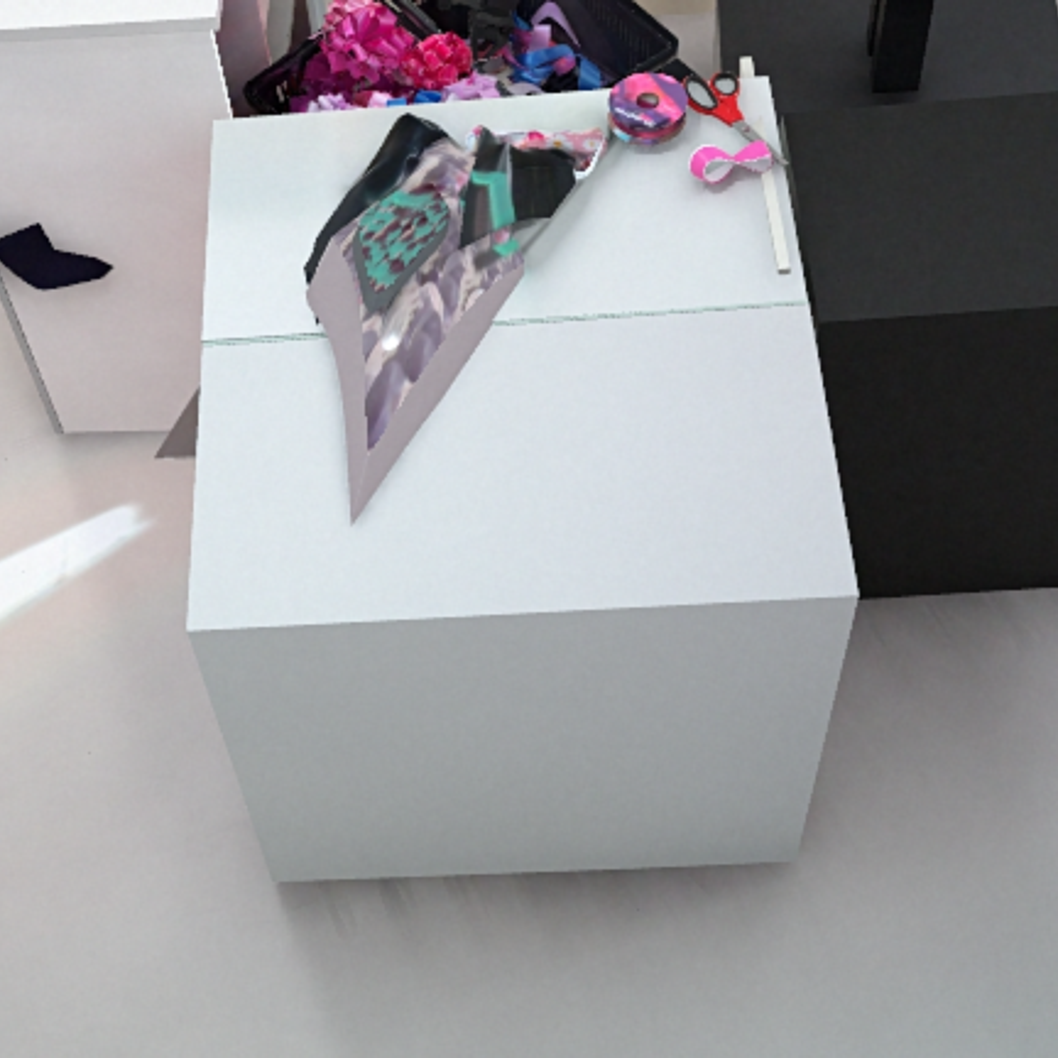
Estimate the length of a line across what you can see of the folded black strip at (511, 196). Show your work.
Actual size ≈ 13.1 cm
Edge pixels: (467, 186), (557, 208)
Apparent size = √((557 - 467)² + (208 - 186)²) = 93 px
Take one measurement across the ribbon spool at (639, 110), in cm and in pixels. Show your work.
Actual size ≈ 10.3 cm
Edge pixels: (610, 110), (685, 110)
Apparent size = 685 - 610 = 75 px
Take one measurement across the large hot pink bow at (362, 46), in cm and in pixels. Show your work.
Actual size ≈ 12.3 cm
Edge pixels: (331, 68), (394, 24)
Apparent size = √((394 - 331)² + (68 - 24)²) = 77 px
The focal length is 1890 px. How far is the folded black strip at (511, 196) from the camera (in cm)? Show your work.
Distance from the camera = focal length · actual size / apparent size = 1890 · 13.1 / 93 = 266.2 cm
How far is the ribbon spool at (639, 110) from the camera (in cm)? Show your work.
Distance from the camera = focal length · actual size / apparent size = 1890 · 10.3 / 75 = 259.6 cm
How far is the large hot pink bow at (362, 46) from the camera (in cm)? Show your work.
Distance from the camera = focal length · actual size / apparent size = 1890 · 12.3 / 77 = 301.9 cm
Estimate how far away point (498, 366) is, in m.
2.504
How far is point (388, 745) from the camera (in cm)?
259.6
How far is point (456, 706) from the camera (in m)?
2.497
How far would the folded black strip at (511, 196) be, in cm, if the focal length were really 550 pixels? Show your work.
Distance from the camera = focal length · actual size / apparent size = 550 · 13.1 / 93 = 77.5 cm
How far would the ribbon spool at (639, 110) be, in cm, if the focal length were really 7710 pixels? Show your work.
Distance from the camera = focal length · actual size / apparent size = 7710 · 10.3 / 75 = 1058.8 cm
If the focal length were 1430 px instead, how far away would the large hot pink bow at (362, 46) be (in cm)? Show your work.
Distance from the camera = focal length · actual size / apparent size = 1430 · 12.3 / 77 = 228.4 cm
